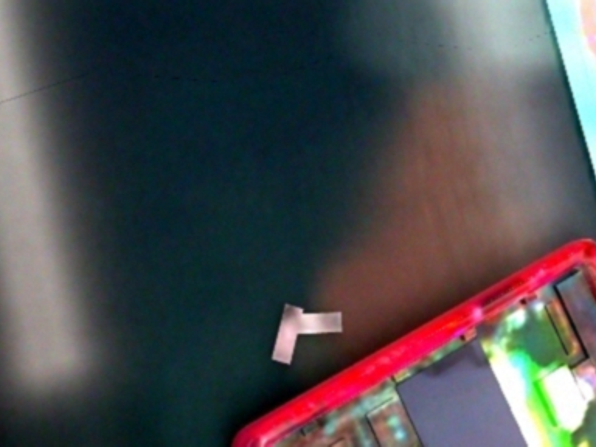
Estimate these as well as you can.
The small white strip near (x=320, y=323) sits 192 millimetres from the camera.
The spot at pixel (x=169, y=287) sits 181 millimetres from the camera.
The spot at pixel (x=45, y=159) sits 175 millimetres from the camera.
The spot at pixel (x=486, y=440) sits 195 millimetres from the camera.
The spot at pixel (x=381, y=228) sits 205 millimetres from the camera.
The spot at pixel (x=207, y=81) sits 193 millimetres from the camera.
